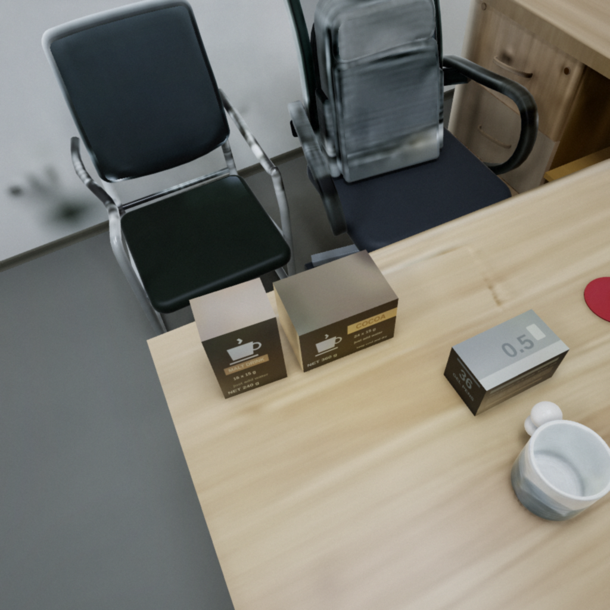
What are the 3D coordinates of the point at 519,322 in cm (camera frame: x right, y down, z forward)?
(29.1, 2.4, 70.2)

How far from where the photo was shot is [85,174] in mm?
1410

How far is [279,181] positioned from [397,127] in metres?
0.360

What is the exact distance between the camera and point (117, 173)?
4.886 ft

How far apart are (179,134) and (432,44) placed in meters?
0.743

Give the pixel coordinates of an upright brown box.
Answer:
(240, 344)

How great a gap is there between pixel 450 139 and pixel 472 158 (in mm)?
108

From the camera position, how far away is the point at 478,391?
66.6 cm

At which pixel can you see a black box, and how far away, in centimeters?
(494, 358), 67.2 centimeters

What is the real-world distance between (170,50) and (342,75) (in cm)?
47.8

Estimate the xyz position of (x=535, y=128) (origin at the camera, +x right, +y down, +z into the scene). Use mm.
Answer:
(620, -473, 1391)

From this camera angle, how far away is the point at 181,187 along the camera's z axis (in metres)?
1.686

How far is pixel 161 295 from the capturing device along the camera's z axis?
4.627 ft

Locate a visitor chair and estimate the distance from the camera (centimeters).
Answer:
(120, 107), 141.8 centimeters

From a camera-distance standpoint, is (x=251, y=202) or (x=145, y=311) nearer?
(x=145, y=311)

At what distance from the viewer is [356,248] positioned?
5.780ft

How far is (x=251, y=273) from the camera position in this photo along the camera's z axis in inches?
57.28

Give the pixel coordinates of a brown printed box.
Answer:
[355,310]

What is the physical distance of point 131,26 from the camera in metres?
1.337

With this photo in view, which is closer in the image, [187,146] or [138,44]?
[138,44]

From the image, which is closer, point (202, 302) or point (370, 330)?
point (202, 302)
